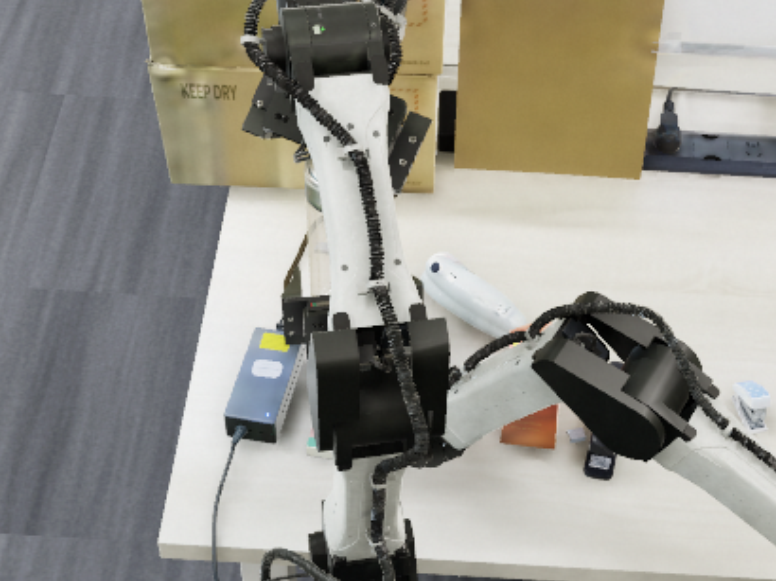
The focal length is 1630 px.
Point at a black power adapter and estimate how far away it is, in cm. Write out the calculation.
Pixel: (269, 407)
Opposite edges: (236, 374), (293, 393)
Apparent size = sqrt((293 - 236)^2 + (393 - 374)^2) = 60 px
True size ≈ 6.0 cm
Distance = focal length * true size / apparent size = 1630 * 6.0 / 60 = 163.0 cm
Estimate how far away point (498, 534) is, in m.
1.571
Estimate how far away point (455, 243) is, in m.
1.822
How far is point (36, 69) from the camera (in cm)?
310.3
